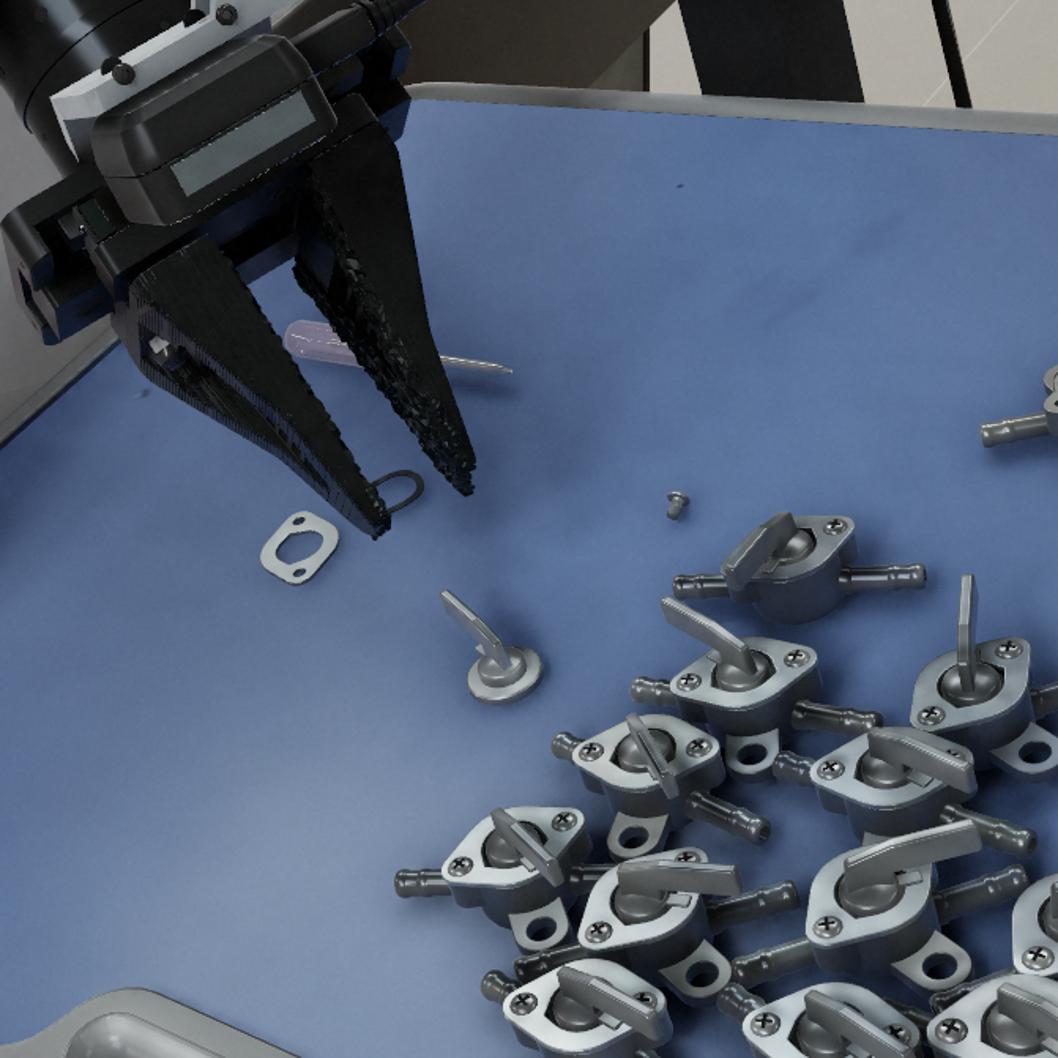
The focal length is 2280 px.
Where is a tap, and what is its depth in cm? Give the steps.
Pixel: (891, 932)
Opposite edges: (860, 847), (895, 980)
Size in pixels = sqrt((895 - 860)^2 + (980 - 847)^2) = 138 px
Real size ≈ 2.5 cm
Depth = focal length * real size / size in pixels = 2280 * 2.5 / 138 = 41.3 cm
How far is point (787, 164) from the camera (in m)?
0.662
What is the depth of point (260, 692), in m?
0.548
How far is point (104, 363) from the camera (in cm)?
70.6
